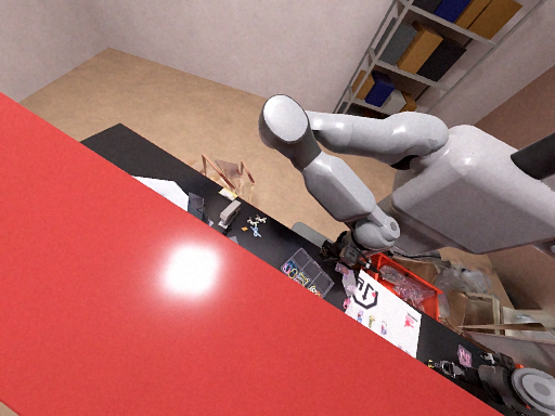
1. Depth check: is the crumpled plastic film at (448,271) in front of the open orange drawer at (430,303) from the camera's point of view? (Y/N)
N
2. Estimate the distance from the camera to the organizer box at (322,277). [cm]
78.6 cm
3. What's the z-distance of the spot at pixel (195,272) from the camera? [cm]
28.0 cm
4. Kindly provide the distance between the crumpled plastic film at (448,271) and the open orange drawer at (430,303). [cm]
58.4 cm
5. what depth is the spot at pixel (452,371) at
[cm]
58.0 cm
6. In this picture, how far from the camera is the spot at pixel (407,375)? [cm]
28.3 cm
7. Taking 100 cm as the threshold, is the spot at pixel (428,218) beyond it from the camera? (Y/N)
N
